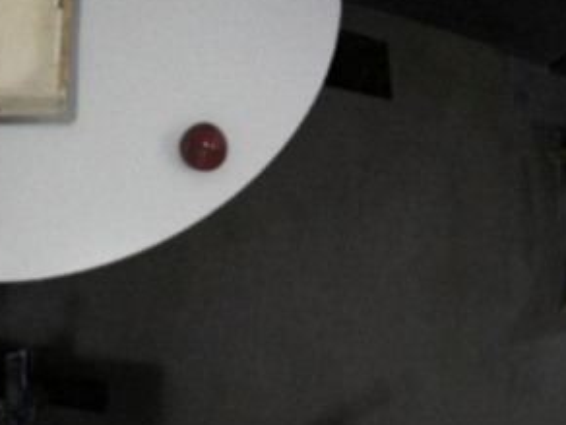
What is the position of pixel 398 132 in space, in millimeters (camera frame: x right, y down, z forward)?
(416, -268, 1533)

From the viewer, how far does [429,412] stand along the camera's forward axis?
4.628ft

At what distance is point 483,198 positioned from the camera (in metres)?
1.632

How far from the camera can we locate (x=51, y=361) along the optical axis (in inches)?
40.77

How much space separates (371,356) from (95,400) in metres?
0.827

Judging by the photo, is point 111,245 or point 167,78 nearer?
point 111,245

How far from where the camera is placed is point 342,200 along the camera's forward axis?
4.618 ft

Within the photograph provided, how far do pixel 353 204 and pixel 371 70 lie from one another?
1.648ft

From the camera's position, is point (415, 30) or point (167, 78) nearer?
point (167, 78)

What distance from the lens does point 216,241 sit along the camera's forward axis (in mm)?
1247

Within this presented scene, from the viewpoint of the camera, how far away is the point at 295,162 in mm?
1373

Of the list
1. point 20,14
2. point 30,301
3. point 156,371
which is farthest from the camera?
point 156,371

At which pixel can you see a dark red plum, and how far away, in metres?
(208,142), 0.449 metres

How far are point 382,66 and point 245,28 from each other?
44.83 inches

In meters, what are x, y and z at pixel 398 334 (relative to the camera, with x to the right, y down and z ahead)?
(0.387, 0.404, 1.407)

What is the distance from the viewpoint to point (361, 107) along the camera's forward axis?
149.6cm

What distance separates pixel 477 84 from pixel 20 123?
1.791 metres

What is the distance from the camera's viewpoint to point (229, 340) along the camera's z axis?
121.7 centimetres
